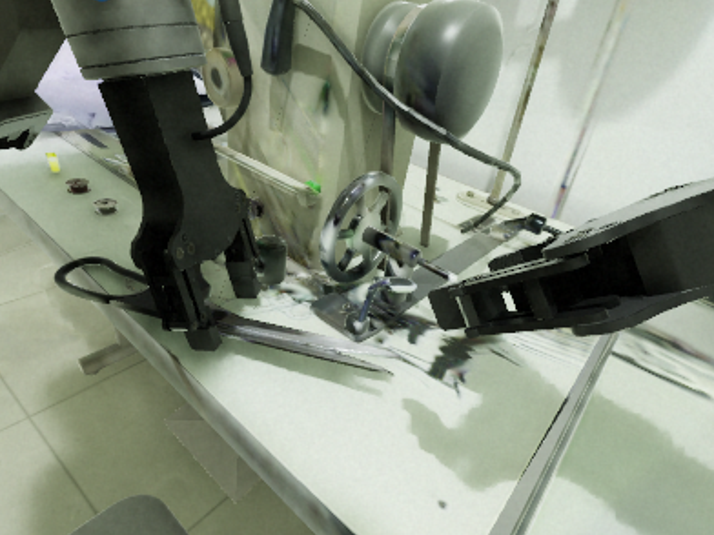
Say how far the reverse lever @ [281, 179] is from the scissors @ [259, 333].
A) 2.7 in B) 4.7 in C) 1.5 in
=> B
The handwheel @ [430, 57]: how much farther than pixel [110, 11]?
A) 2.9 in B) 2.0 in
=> A
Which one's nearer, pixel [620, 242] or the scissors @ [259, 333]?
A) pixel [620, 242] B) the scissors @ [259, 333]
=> A
